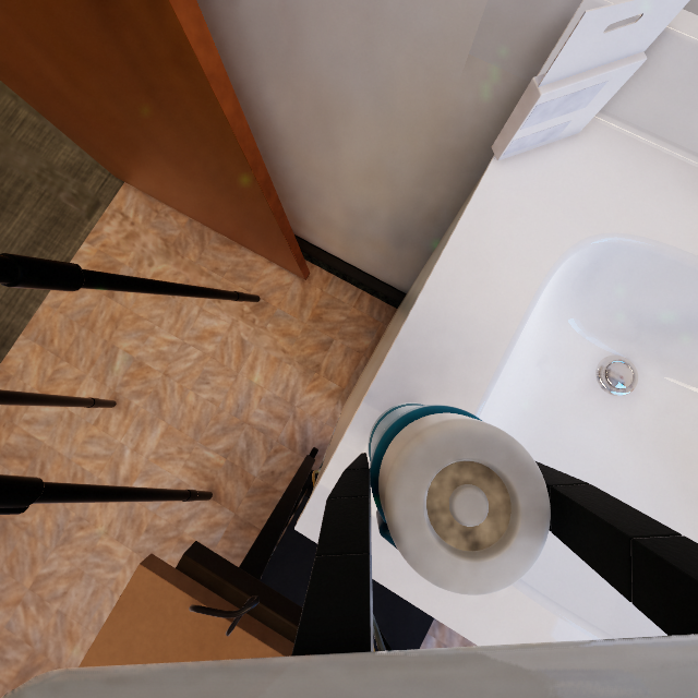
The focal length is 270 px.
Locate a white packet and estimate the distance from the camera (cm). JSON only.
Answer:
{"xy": [546, 115], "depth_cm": 20.8}

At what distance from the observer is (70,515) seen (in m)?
1.026

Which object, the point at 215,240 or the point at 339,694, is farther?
the point at 215,240

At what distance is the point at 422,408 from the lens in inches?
4.84

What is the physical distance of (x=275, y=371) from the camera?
3.512 ft

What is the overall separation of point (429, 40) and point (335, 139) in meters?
0.224

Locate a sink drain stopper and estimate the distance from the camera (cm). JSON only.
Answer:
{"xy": [615, 375], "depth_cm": 35.5}

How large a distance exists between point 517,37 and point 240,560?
142.3cm

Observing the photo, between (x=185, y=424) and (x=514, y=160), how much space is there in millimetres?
1223

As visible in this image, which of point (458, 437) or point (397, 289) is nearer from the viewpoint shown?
point (458, 437)

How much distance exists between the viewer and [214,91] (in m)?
0.376

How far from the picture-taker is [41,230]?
45.35 inches

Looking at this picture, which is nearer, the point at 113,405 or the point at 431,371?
the point at 431,371

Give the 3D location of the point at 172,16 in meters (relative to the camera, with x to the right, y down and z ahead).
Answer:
(-0.196, -0.370, 0.300)

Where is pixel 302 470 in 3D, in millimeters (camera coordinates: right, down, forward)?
(-139, 365, 809)

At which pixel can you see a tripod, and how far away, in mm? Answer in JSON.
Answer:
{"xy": [24, 276], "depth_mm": 343}

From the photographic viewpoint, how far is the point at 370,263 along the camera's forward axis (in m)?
0.881

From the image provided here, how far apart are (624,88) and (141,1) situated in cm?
50.2

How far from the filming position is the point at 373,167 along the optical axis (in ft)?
1.613

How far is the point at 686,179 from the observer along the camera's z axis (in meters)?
0.240
